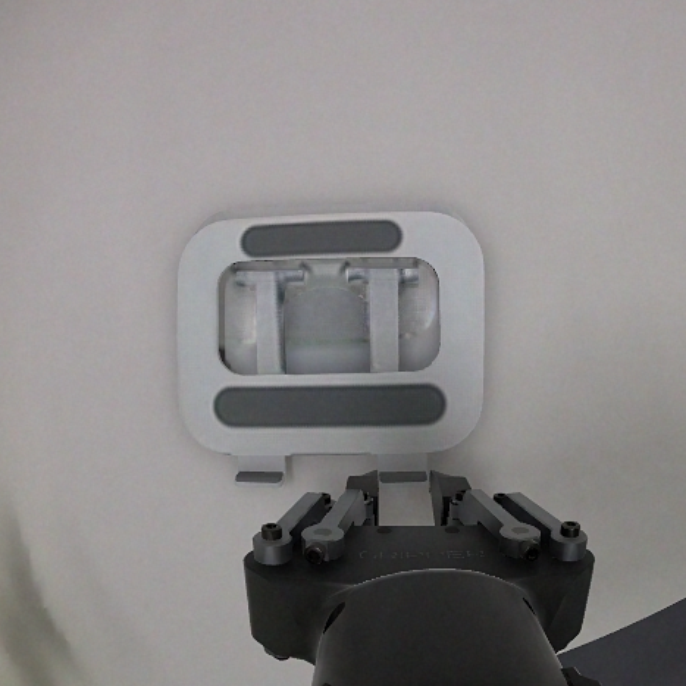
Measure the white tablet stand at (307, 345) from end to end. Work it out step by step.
Actual span ≈ 15.1 cm
Edges: (177, 345), (482, 345)
Apparent span = 482 − 177 = 305 px
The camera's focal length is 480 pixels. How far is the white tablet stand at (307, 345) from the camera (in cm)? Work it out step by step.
Depth = focal length × actual span ÷ apparent span = 480 × 15.1 ÷ 305 = 23.8 cm
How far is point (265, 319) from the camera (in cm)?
23.0
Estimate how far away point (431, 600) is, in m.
0.076
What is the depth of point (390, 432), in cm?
23.0
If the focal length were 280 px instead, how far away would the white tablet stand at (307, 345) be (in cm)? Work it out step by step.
Depth = focal length × actual span ÷ apparent span = 280 × 15.1 ÷ 305 = 13.9 cm
